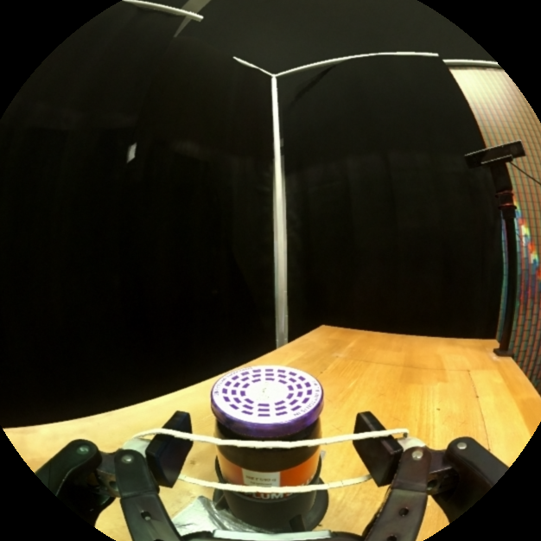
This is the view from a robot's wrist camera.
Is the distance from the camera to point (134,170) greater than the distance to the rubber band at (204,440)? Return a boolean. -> True
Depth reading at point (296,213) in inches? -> 35.5
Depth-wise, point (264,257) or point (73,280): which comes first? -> point (73,280)
